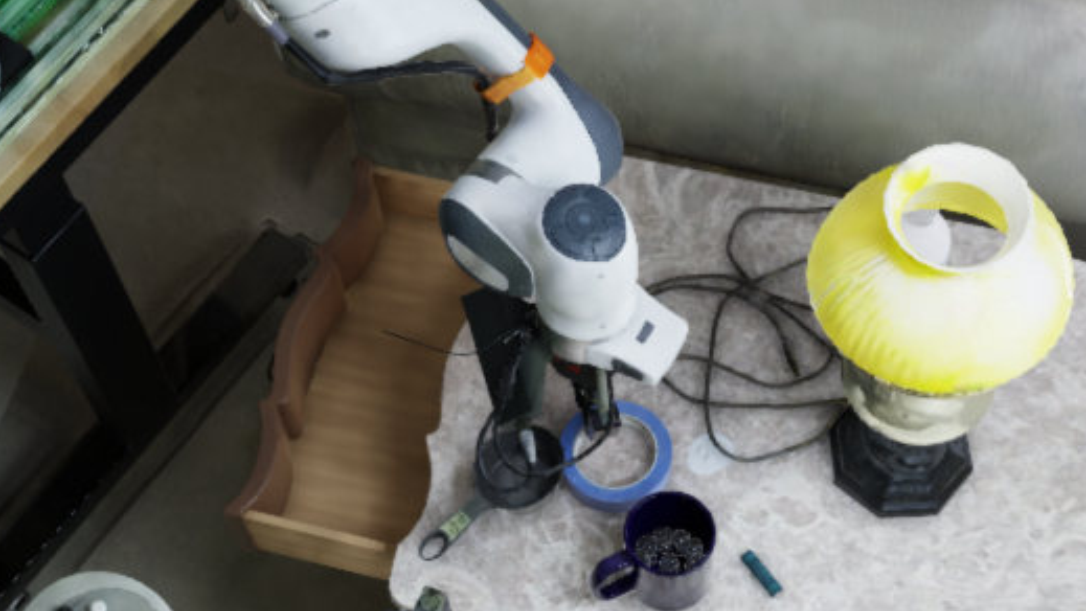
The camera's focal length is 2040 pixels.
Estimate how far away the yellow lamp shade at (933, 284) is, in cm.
160.1
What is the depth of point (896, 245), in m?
1.570
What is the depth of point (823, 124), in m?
2.005
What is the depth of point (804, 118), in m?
2.007
